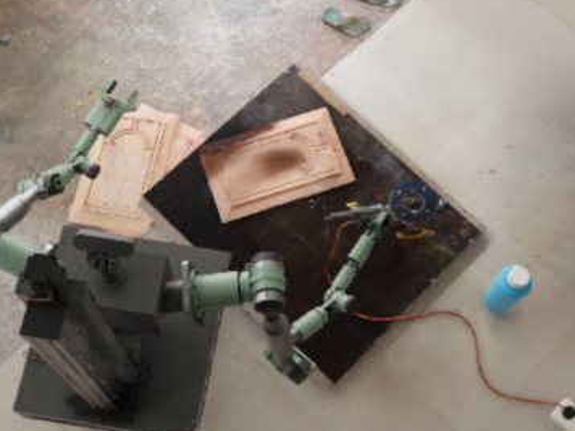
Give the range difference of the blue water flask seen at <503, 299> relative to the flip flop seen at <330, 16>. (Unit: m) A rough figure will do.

-0.8

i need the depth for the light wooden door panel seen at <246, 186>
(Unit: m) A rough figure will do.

3.4

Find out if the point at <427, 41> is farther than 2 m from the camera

Yes.

